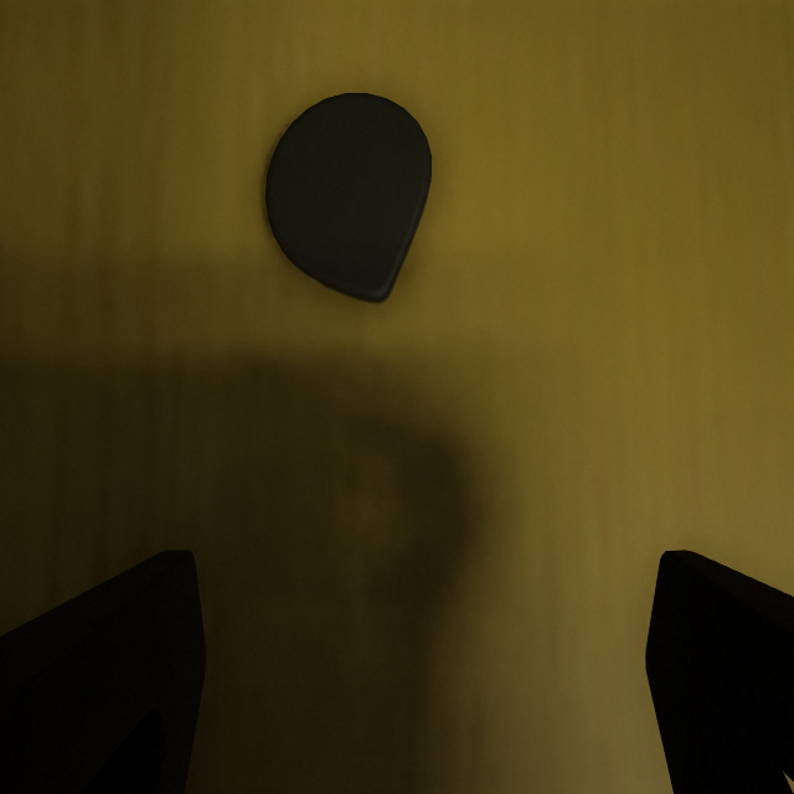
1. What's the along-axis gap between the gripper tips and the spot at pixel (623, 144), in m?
About 0.059 metres along the axis.
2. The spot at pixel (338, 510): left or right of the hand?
Easy: left.
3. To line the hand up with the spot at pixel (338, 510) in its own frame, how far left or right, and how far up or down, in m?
You'd move 0.011 metres left and 0.010 metres down.
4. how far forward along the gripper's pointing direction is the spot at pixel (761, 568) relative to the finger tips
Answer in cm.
About 2.9 centimetres.
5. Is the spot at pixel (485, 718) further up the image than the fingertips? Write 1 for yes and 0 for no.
0.
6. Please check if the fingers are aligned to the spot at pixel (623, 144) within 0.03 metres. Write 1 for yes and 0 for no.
0
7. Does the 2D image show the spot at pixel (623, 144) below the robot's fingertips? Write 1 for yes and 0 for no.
0.
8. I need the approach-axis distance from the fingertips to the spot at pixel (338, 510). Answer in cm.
3.4 centimetres ahead.
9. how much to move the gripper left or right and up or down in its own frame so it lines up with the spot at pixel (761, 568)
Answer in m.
Move 0.048 metres right and 0.016 metres down.
